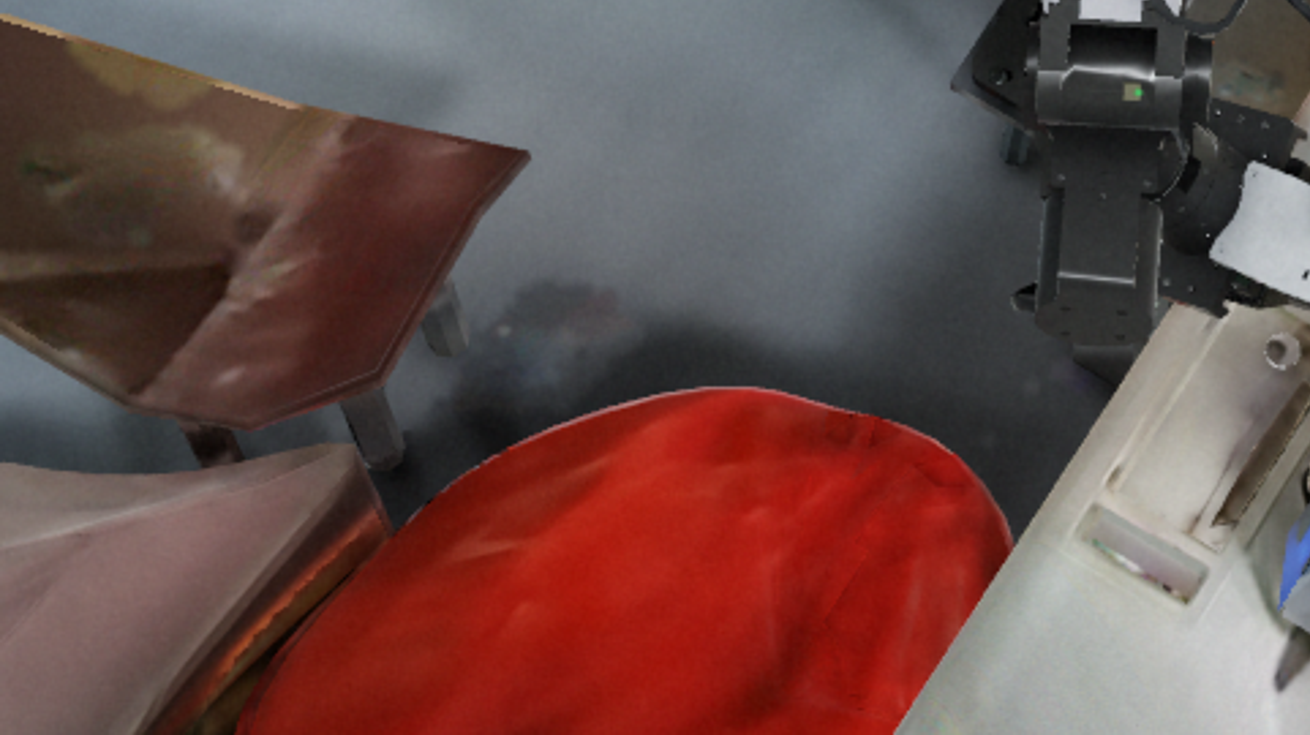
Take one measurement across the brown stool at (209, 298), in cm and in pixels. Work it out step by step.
Real size: about 20.0 cm
Opposite edges: (177, 422), (263, 93)
Size in the image = sqrt((263 - 177)^2 + (422 - 93)^2) = 340 px
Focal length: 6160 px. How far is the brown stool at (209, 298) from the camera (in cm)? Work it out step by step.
Distance from the camera = focal length * real size / size in the image = 6160 * 20.0 / 340 = 362.4 cm
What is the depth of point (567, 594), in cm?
348.6
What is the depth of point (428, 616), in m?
3.52
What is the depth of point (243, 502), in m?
3.53
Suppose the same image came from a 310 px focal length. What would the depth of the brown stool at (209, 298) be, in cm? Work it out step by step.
Distance from the camera = focal length * real size / size in the image = 310 * 20.0 / 340 = 18.2 cm
